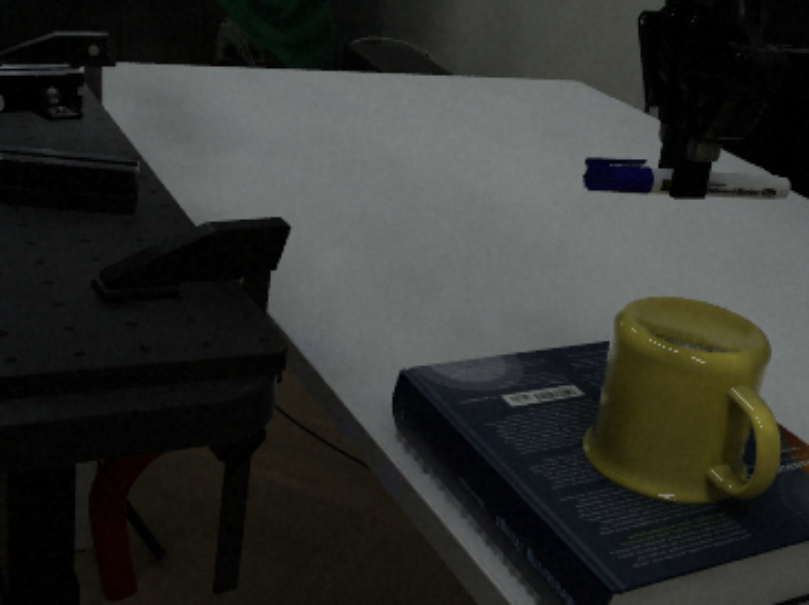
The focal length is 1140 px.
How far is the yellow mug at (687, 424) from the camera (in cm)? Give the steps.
Physical size ≈ 11.9 cm
Endpoints: (667, 502), (719, 305)
Size in the image = √((719 − 667)² + (502 − 305)²) = 204 px
Distance from the camera = focal length × physical size / size in the image = 1140 × 11.9 / 204 = 66.5 cm
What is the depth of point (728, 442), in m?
0.622
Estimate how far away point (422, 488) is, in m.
0.675
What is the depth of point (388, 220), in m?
1.098
